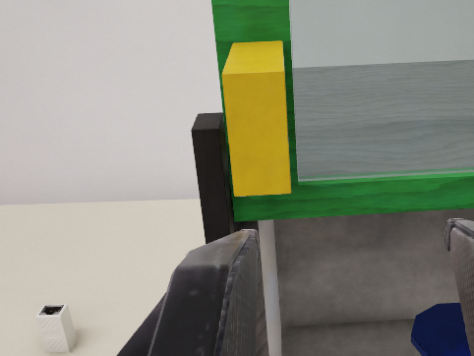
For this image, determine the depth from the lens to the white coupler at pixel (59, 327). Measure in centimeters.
45.2 centimeters
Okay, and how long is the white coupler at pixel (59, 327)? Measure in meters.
0.038 meters
